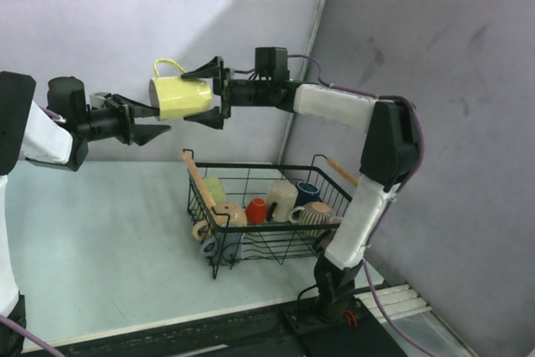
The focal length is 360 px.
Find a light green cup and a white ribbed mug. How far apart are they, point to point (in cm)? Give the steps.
Light green cup: pixel (167, 94), depth ~ 69.4 cm
White ribbed mug: pixel (277, 192), depth ~ 101.6 cm
Difference across the image ~ 29.7 cm
Depth difference = 101.6 - 69.4 = 32.2 cm
Distance = sqrt(difference across the image**2 + depth difference**2) = sqrt(29.7**2 + 32.2**2) = 43.8 cm
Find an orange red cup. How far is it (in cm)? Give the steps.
Pixel: (252, 210)
Edges: (255, 197), (255, 223)
Apparent size = 223 - 197 = 26 px
Actual size ~ 7.3 cm
Depth = focal length * actual size / apparent size = 360 * 7.3 / 26 = 101.1 cm
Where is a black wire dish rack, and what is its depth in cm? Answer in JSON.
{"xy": [197, 177], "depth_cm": 81.8}
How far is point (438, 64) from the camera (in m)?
0.86
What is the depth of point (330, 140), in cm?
121.9
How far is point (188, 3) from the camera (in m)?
1.07
